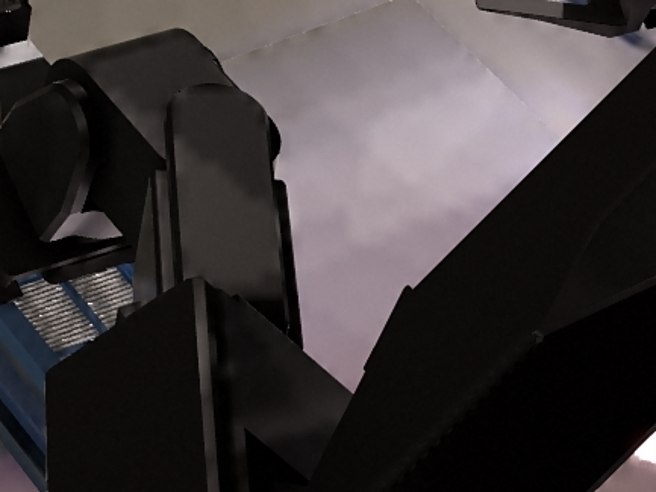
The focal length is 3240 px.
Prompt: Hey, which is nearer the camera, pixel (474, 159) or pixel (541, 344)?
Response: pixel (541, 344)

Prompt: Depth of pixel (594, 143) from the viewer? (Unit: inches)
Response: approximately 45.0 in

Prompt: Straight-line distance, pixel (190, 480) to pixel (474, 159)? (Unit: inches)
Response: approximately 28.5 in

Prompt: Work out how far pixel (258, 143) is from the camera's viewpoint. (Unit: inches)
Response: approximately 52.5 in

